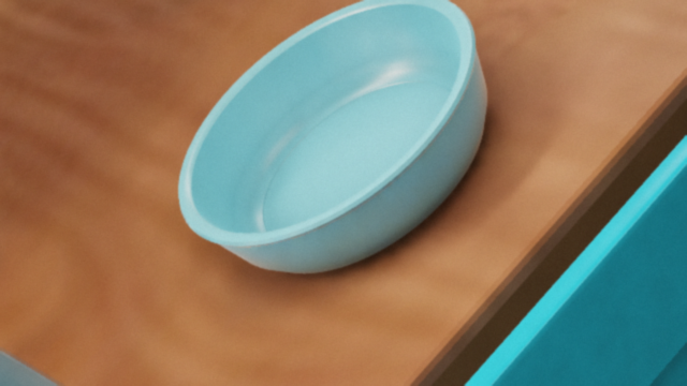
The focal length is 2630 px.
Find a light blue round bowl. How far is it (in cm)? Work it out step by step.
Position in the image: (360, 93)
Endpoints: (208, 240), (475, 39)
Apparent size = √((475 - 208)² + (240 - 39)²) = 334 px
Physical size ≈ 6.9 cm
Depth = focal length × physical size / apparent size = 2630 × 6.9 / 334 = 54.3 cm
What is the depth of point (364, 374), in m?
0.51
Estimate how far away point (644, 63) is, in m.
0.53
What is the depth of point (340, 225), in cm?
52.5
